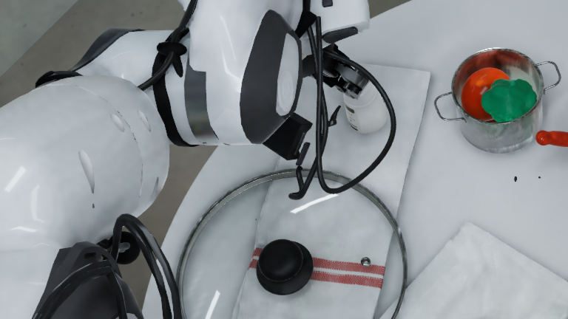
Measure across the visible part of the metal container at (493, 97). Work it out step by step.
Actual span ≈ 10.9 cm
Opposite edges: (473, 146), (514, 50)
Span in pixels = sqrt((514 - 473)^2 + (146 - 50)^2) = 104 px
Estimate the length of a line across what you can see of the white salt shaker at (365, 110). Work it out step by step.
Actual span ≈ 4.3 cm
Opposite edges: (346, 115), (385, 106)
Span in pixels = sqrt((385 - 346)^2 + (115 - 106)^2) = 40 px
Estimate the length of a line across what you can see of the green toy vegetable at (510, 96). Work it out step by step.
Actual span ≈ 5.1 cm
Opposite edges: (491, 115), (526, 81)
Span in pixels = sqrt((526 - 491)^2 + (115 - 81)^2) = 49 px
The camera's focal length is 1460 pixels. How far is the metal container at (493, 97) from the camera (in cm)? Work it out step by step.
Distance from the camera = focal length * actual span / span in pixels = 1460 * 10.9 / 104 = 153.0 cm
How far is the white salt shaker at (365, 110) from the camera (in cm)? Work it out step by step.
Distance from the camera = focal length * actual span / span in pixels = 1460 * 4.3 / 40 = 156.9 cm
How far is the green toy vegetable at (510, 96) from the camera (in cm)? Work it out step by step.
Distance from the camera = focal length * actual span / span in pixels = 1460 * 5.1 / 49 = 152.0 cm
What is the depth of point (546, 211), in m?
1.502
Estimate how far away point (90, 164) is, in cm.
91.0
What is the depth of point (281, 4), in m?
1.210
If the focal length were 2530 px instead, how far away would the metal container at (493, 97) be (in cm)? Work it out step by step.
Distance from the camera = focal length * actual span / span in pixels = 2530 * 10.9 / 104 = 265.2 cm
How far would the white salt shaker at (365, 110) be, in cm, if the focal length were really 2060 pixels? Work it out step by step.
Distance from the camera = focal length * actual span / span in pixels = 2060 * 4.3 / 40 = 221.4 cm
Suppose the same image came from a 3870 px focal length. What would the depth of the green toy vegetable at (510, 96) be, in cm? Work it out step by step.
Distance from the camera = focal length * actual span / span in pixels = 3870 * 5.1 / 49 = 402.8 cm
